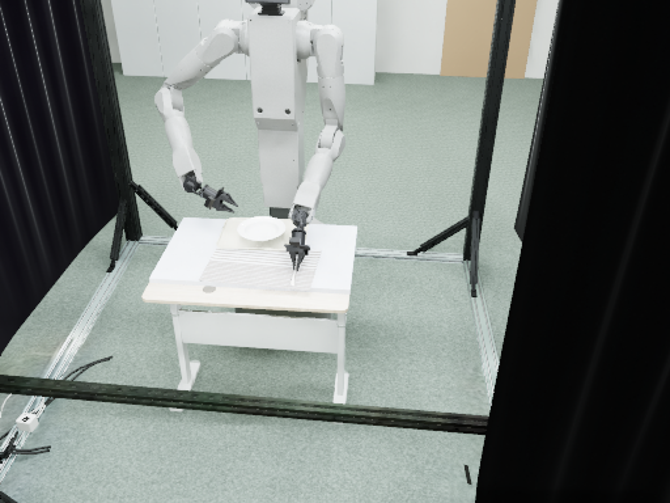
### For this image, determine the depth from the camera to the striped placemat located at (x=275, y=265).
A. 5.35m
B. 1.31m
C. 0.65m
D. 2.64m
D.

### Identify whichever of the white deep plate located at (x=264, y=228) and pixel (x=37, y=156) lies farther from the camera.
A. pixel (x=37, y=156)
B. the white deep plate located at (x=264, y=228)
A.

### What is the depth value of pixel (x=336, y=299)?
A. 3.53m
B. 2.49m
B.

